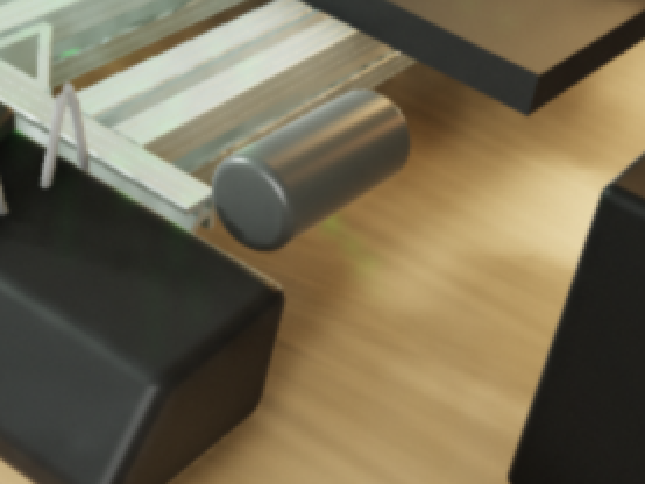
**Question:** Which is the more distant of the small black box at x=75, y=403 and pixel x=180, y=61?
Options: the small black box at x=75, y=403 | pixel x=180, y=61
**Answer:** pixel x=180, y=61

**Question:** I want to know how far pixel x=403, y=268 is from the camera.
Options: 0.22 meters | 0.66 meters | 0.46 meters | 0.32 meters
**Answer:** 0.46 meters

**Question:** Could you estimate how far pixel x=299, y=112 is from the camera?
Options: 0.26 meters | 0.51 meters
**Answer:** 0.51 meters

**Question:** Figure out whether pixel x=469, y=299 or pixel x=587, y=268 is nearer the camera.
Options: pixel x=587, y=268 | pixel x=469, y=299
**Answer:** pixel x=587, y=268

